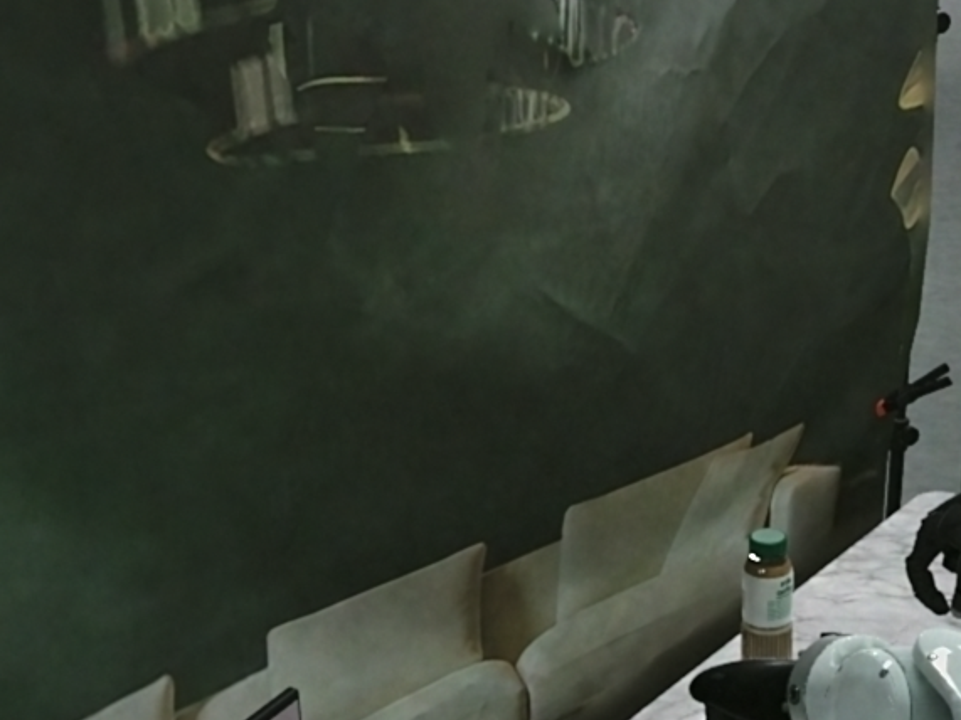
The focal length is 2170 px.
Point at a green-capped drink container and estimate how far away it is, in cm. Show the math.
Location: (768, 614)
Endpoints: (742, 593), (792, 593)
Size in pixels = 792 - 742 = 50 px
Real size ≈ 5.1 cm
Depth = focal length * real size / size in pixels = 2170 * 5.1 / 50 = 221.3 cm
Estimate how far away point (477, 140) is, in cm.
209.3
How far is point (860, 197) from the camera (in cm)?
262.5
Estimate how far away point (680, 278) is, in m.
2.366
